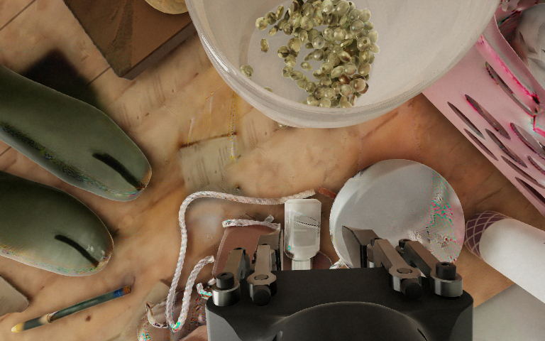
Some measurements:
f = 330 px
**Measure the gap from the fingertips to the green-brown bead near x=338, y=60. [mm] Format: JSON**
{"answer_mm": 150}

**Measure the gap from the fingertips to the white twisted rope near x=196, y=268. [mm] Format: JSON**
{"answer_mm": 126}

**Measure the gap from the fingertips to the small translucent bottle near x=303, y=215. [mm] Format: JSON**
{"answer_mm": 68}

